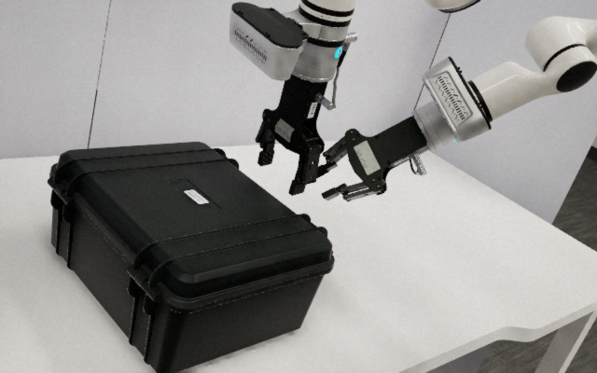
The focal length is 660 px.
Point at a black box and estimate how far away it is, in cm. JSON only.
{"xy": [153, 221], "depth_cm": 66.4}
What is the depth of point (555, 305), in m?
1.025
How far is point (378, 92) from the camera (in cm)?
144.4
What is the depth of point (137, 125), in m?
1.092
